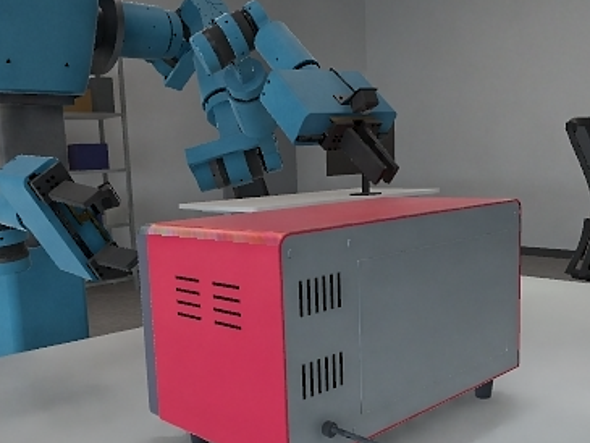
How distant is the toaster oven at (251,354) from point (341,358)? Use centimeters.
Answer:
7.0 centimeters
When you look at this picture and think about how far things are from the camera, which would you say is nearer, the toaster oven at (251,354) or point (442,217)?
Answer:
the toaster oven at (251,354)
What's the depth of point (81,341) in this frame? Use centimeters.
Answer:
96.6 centimeters
